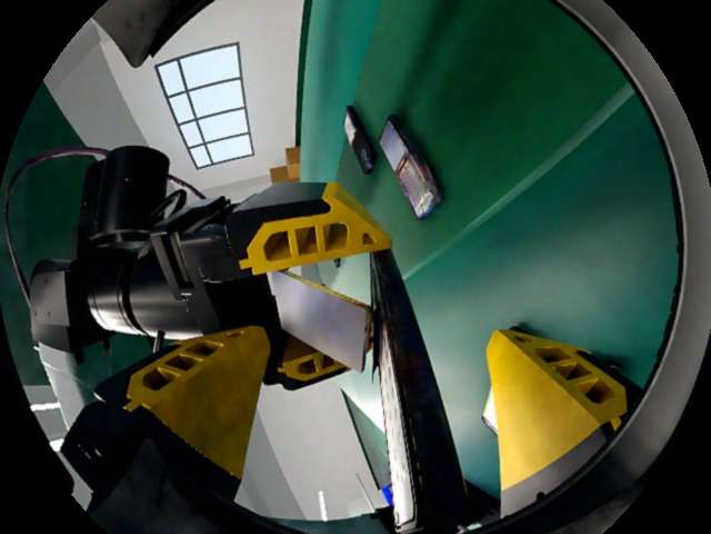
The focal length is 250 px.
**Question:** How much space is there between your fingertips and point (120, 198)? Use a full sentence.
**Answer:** The straight-line distance between the gripper tips and point (120, 198) is 172 millimetres.

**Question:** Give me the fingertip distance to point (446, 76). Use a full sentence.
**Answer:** The gap from the gripper tips to point (446, 76) is around 208 millimetres.

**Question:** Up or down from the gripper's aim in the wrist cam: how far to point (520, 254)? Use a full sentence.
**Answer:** In the gripper's frame, point (520, 254) sits relative to its pointing line, up or down, at 8 millimetres up.

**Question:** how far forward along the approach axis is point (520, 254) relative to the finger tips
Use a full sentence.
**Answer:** Along the gripper's pointing direction, point (520, 254) lies ahead of the fingertips by 74 millimetres.

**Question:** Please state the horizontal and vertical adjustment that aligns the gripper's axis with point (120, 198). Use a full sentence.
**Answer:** Aligning the claw with point (120, 198) in the gripper frame takes 160 millimetres left and 59 millimetres up.

